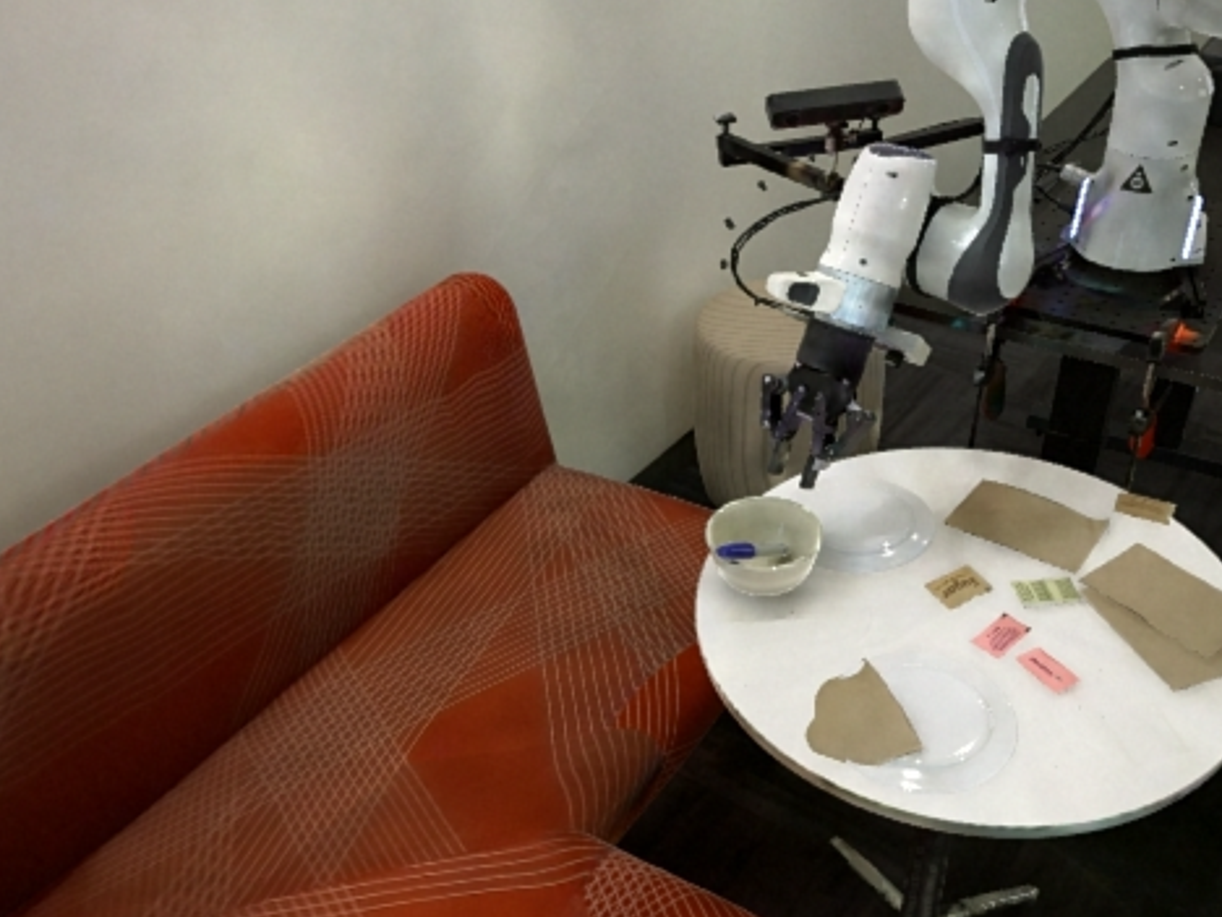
The brown flat sheet seen at x=842, y=706 width? Tell me briefly. Close to 9.9 cm.
Could you estimate how far the clear plate seen at x=962, y=696 is from the camera? Tell me briefly. Maybe 113.7 cm.
